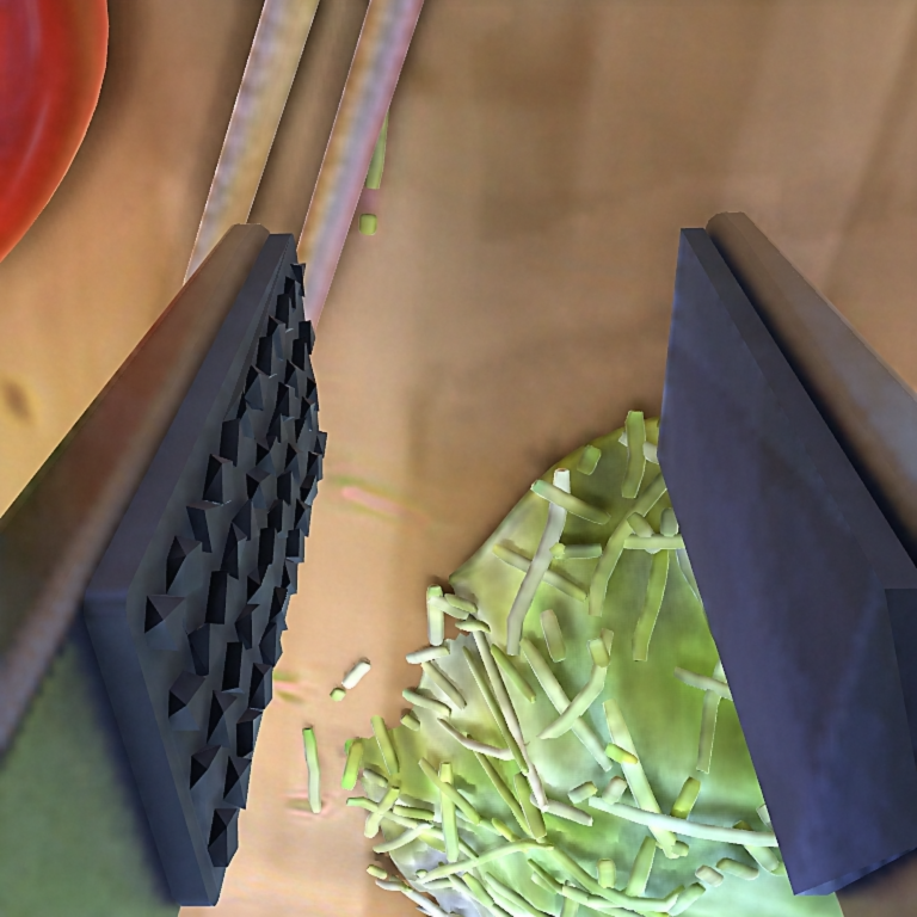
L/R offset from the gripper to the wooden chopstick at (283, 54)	left by 2.5 centimeters
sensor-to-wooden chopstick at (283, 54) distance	11.3 centimeters
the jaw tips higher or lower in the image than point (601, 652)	higher
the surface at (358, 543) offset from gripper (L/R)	left by 2.0 centimeters
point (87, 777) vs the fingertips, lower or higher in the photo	lower
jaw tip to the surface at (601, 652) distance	6.7 centimeters
